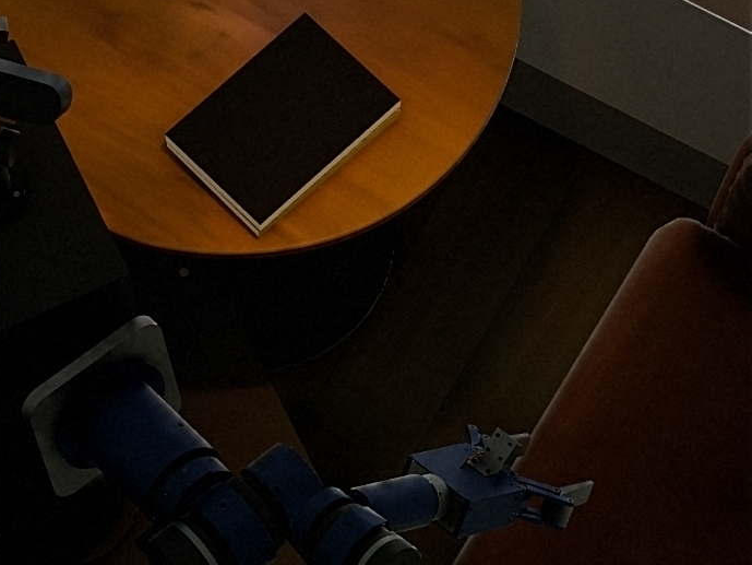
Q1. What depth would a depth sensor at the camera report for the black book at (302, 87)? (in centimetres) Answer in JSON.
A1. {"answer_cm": 397}

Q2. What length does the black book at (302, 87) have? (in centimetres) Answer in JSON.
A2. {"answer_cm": 24}

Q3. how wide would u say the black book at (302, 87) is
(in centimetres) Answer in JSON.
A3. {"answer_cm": 17}

